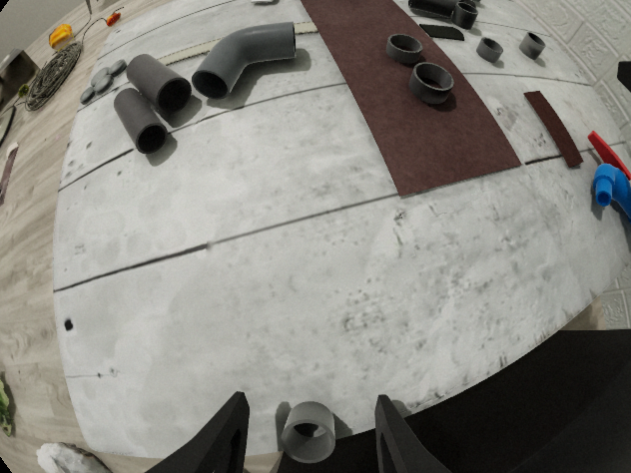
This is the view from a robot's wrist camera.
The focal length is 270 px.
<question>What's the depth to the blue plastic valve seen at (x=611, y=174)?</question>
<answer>about 11.8 centimeters</answer>
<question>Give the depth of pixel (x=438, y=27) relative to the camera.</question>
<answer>about 18.7 centimeters</answer>
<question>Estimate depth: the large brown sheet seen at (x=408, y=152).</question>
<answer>about 14.9 centimeters</answer>
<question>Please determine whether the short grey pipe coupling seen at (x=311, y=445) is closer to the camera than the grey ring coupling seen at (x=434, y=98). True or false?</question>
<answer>true</answer>
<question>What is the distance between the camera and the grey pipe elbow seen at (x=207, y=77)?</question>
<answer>about 16.4 centimeters</answer>
